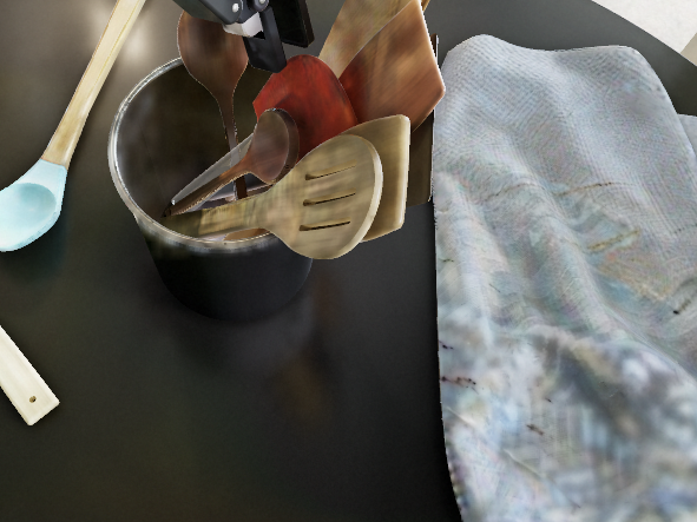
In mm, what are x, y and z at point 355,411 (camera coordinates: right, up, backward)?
(4, -111, -564)

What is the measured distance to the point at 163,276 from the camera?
21.59 inches

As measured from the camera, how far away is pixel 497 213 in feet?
2.06

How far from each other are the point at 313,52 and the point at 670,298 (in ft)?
1.18

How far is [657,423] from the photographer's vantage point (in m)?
0.56

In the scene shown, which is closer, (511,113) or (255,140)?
(255,140)

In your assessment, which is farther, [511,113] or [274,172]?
[511,113]

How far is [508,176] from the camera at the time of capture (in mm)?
633

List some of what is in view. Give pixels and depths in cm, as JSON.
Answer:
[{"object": "dark spoon", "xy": [278, 126], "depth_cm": 42.8}, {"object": "grey blue cloth", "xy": [605, 200], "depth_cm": 63.4}, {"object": "slotted spoon", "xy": [287, 216], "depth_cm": 40.9}, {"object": "blue spoon", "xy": [32, 191], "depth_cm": 59.3}]

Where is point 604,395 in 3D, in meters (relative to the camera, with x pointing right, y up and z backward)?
(0.182, -0.096, -0.571)

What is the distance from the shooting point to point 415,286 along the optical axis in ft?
1.99

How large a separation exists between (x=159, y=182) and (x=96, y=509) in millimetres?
243

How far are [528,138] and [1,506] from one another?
0.50m

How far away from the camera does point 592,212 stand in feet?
2.08

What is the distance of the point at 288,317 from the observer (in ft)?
1.92

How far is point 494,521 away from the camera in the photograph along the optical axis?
0.53m

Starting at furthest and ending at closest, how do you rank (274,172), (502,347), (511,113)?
(511,113) > (502,347) > (274,172)

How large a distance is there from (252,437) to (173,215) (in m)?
0.18
